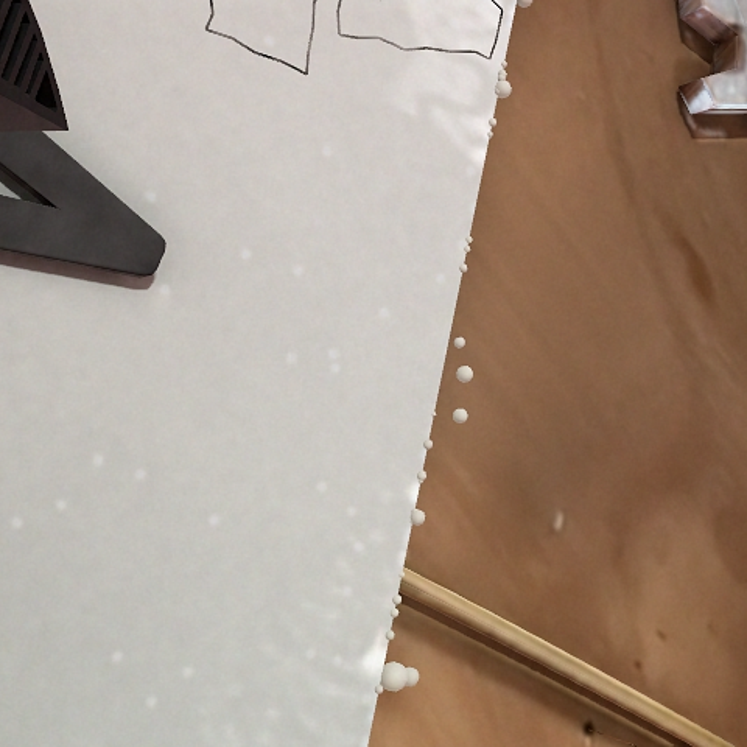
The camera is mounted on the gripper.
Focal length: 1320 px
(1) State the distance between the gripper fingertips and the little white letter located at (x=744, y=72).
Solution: 22.8 cm
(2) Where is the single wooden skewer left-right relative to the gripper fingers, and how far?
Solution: right: 7.9 cm
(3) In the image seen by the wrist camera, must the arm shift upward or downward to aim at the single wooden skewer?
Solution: down
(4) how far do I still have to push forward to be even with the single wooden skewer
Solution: 17.0 cm
